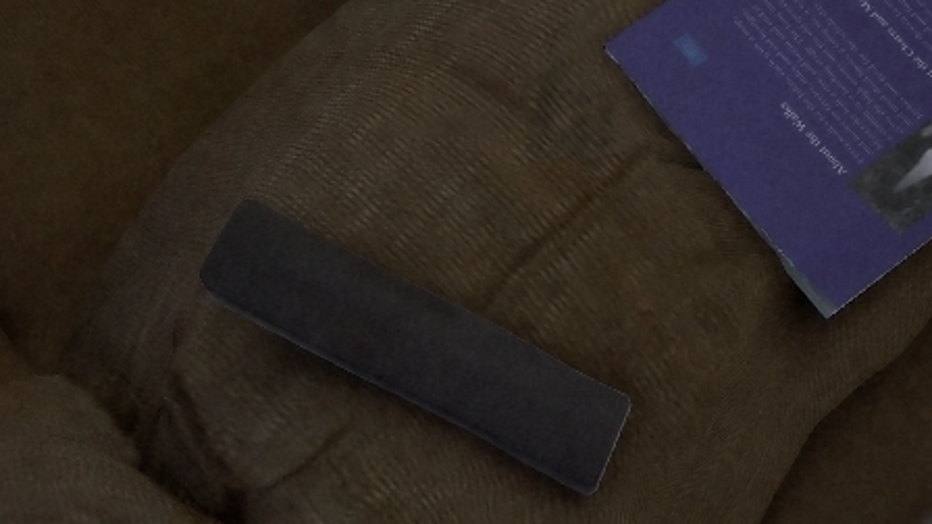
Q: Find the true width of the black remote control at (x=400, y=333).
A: 4.4 centimetres
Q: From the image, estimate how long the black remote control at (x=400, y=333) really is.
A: 17.8 centimetres
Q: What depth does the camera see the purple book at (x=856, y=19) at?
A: 72.1 centimetres
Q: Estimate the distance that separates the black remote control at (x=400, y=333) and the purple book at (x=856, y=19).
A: 25.1 centimetres
